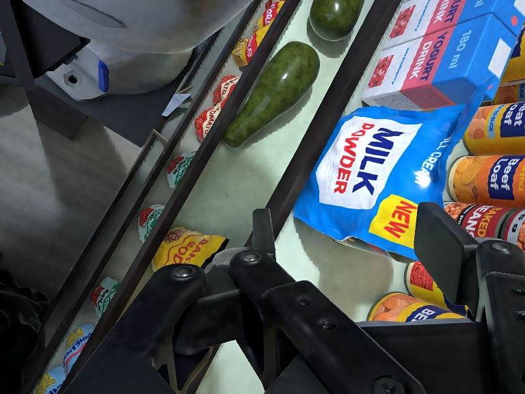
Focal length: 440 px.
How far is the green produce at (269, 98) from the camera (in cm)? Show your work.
Physical size ≈ 18.7 cm
Endpoints: (231, 148), (311, 46)
Size in the image = √((311 − 231)² + (148 − 46)²) = 130 px
Depth = focal length × physical size / size in the image = 440 × 18.7 / 130 = 63.3 cm
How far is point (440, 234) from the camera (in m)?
0.146
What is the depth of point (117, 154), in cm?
133.6
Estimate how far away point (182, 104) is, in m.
1.236
